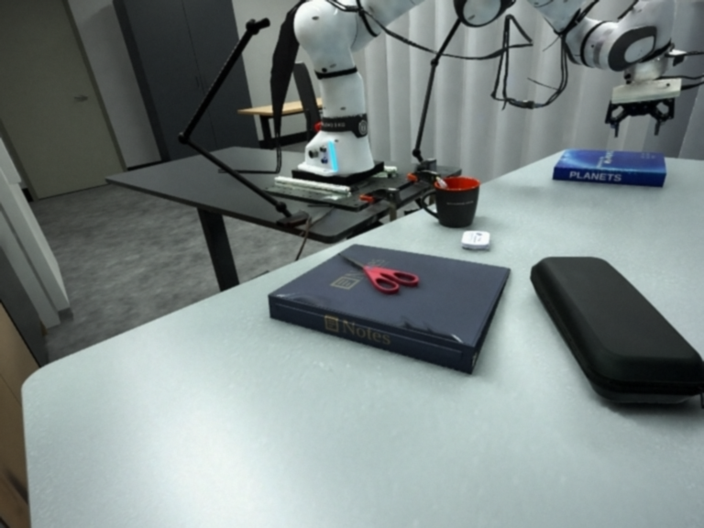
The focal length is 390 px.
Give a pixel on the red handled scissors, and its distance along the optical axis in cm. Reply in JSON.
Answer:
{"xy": [374, 277], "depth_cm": 58.3}

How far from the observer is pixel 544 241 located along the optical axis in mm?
713

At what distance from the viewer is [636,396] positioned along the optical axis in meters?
0.369

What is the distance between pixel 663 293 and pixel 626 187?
0.503 meters

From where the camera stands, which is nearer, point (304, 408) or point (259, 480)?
point (259, 480)

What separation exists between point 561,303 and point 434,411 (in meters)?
0.203

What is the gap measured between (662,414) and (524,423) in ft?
0.424

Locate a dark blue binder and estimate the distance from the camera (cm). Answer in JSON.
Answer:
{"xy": [379, 321], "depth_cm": 47.6}

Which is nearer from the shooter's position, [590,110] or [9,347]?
[9,347]

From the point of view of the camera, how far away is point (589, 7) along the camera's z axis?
2.895 feet

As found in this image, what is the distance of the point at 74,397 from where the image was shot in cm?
45.8

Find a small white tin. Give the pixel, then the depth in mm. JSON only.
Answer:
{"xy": [477, 240], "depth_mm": 707}

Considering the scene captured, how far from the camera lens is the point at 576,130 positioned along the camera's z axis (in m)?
2.544

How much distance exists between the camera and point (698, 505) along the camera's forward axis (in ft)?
0.970

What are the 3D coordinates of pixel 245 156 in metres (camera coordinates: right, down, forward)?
(-0.454, -0.458, 1.650)

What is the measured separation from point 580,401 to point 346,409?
236 mm

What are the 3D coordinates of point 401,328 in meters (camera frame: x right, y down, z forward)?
(0.059, 0.077, 0.461)

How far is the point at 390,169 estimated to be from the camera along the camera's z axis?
3.647ft

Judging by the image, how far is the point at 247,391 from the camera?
442 mm

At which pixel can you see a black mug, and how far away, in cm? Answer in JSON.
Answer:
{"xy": [457, 199], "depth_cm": 76.1}

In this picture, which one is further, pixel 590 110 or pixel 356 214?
pixel 590 110

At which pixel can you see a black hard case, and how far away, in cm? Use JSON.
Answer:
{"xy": [615, 315], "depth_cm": 41.6}
